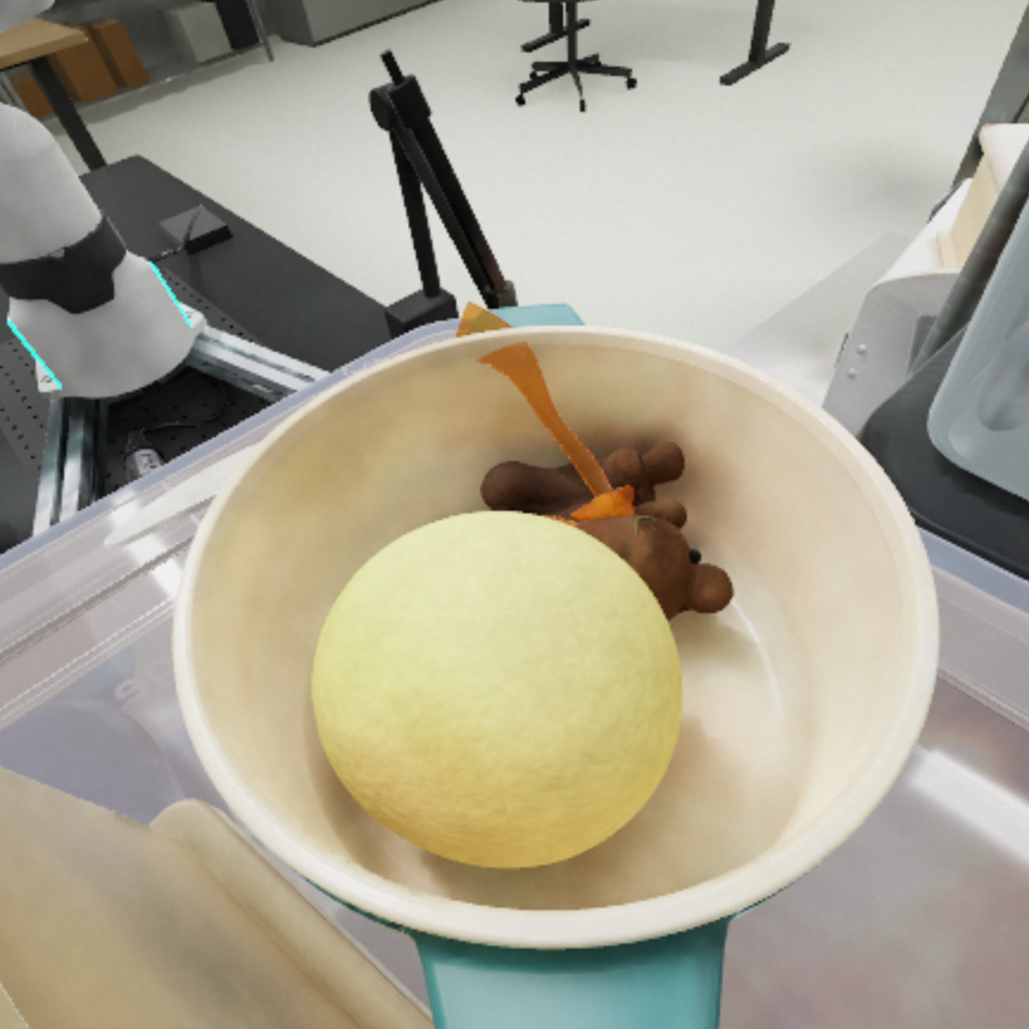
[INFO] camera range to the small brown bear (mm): 153
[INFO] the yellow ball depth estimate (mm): 85
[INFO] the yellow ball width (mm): 60
